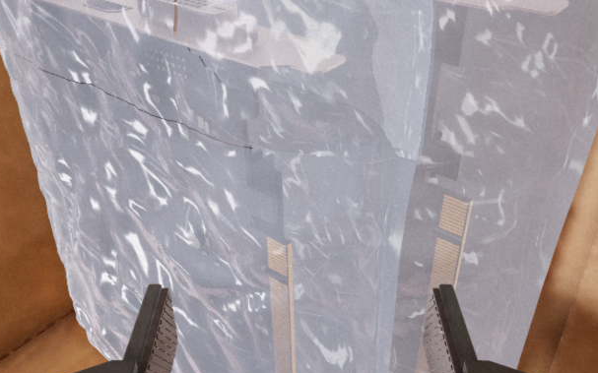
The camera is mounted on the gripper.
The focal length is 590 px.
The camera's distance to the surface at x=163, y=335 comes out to 13.5 cm.
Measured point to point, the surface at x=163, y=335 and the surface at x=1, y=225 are 12.2 cm apart.
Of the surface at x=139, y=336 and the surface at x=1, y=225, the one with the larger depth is the surface at x=1, y=225.
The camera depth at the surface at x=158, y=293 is 13.8 cm.
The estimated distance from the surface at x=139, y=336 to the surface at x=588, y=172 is 10.9 cm.
